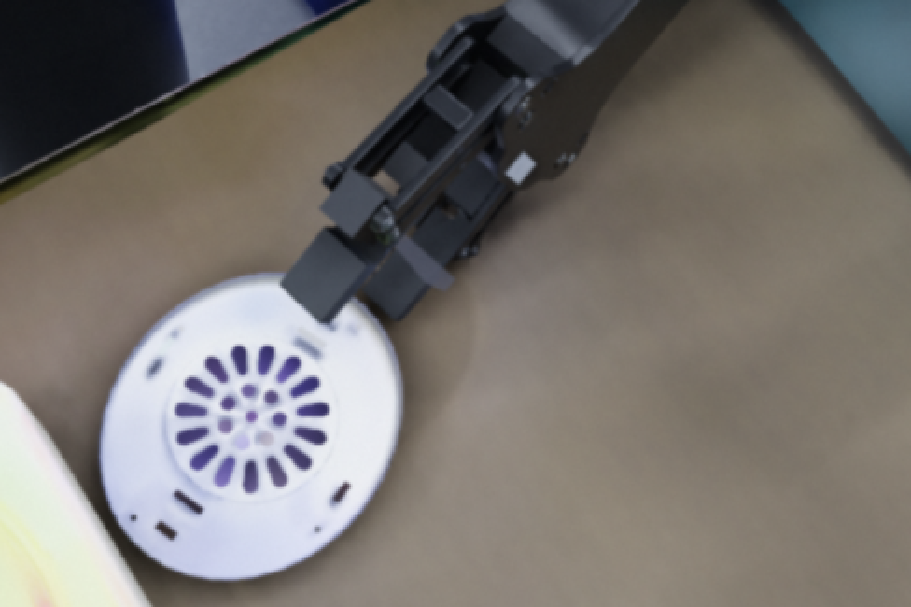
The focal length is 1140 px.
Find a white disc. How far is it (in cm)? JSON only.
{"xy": [243, 368], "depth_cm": 34.4}
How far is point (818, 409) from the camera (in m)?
0.35
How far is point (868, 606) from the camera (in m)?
0.33
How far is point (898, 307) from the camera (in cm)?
36.0
